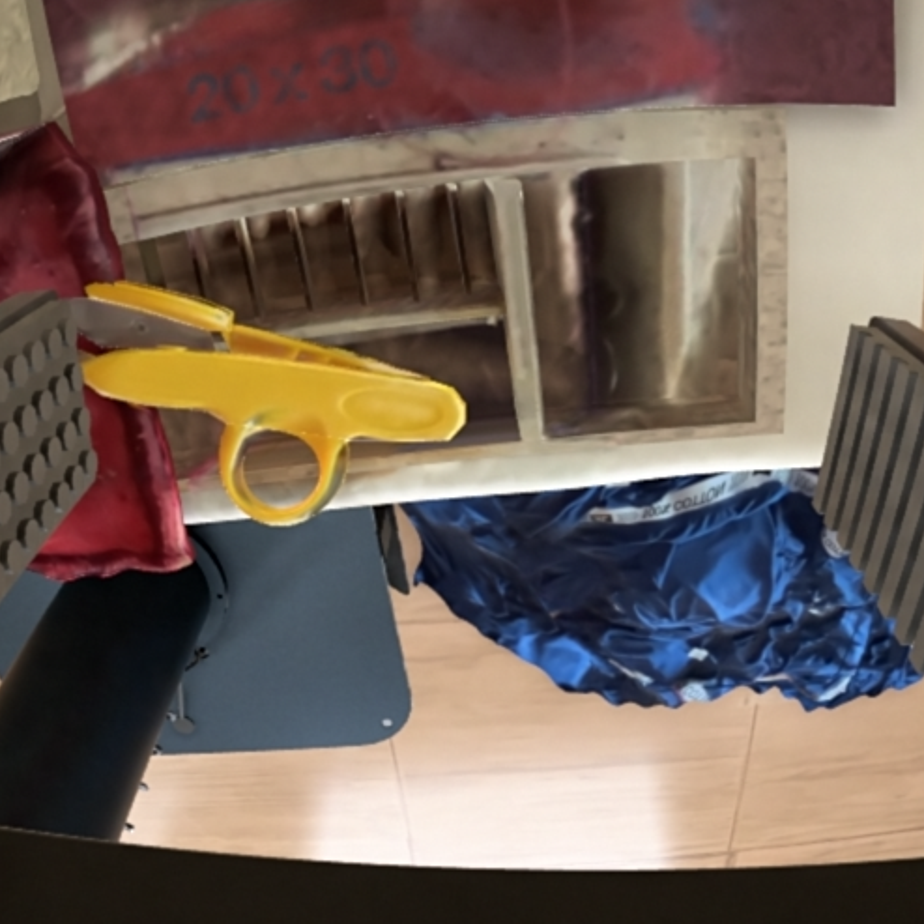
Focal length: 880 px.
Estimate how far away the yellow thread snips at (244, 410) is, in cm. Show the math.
Physical span: about 4.1 cm
Edge pixels: (221, 478), (271, 333)
Span in the image = sqrt((271 - 221)^2 + (478 - 333)^2) = 153 px
Depth = focal length * physical span / span in the image = 880 * 4.1 / 153 = 23.6 cm
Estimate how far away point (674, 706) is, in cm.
130.3
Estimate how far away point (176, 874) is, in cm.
2.4
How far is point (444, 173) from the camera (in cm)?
19.5
